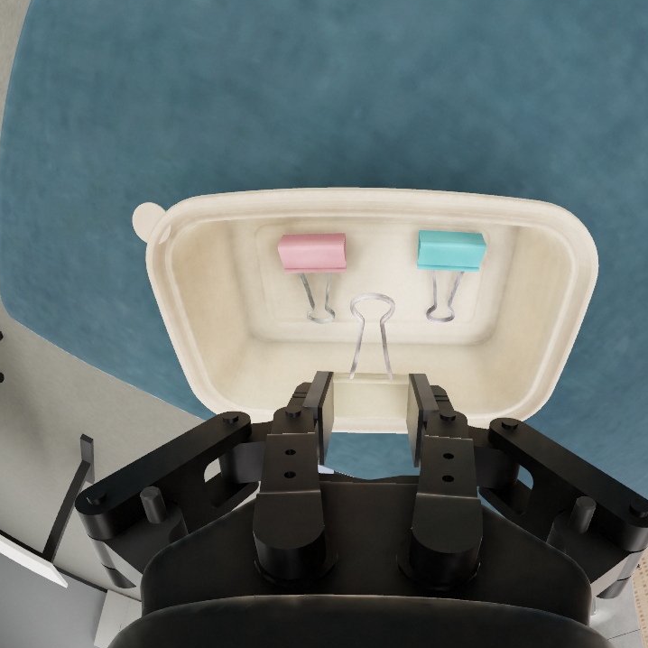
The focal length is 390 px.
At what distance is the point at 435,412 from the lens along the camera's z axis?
0.114m

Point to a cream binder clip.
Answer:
[375,388]

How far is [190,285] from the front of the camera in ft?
0.561

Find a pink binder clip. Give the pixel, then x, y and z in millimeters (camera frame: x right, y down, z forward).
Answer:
[332,248], at (4, -35, 179)

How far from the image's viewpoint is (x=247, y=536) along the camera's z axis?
0.066m

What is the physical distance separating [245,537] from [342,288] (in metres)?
0.155

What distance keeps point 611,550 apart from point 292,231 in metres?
0.179

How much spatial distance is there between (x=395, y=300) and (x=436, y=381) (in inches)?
1.96

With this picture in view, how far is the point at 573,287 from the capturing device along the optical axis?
5.43 inches

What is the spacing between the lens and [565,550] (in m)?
0.062

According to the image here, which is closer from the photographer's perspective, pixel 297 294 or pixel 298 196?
pixel 298 196

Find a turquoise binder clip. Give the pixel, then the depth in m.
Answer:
(467,251), 0.172 m

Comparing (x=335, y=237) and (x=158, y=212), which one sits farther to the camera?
(x=335, y=237)

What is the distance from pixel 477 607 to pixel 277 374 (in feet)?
0.650

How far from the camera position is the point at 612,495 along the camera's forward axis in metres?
0.065

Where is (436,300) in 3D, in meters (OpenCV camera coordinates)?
(0.058, -0.013, 0.198)

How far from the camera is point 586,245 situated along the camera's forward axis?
122mm

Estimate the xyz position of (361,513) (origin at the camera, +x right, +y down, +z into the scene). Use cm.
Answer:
(0.7, 3.8, 7.2)

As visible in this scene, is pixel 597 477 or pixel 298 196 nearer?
pixel 597 477

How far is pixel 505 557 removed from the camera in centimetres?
5.6
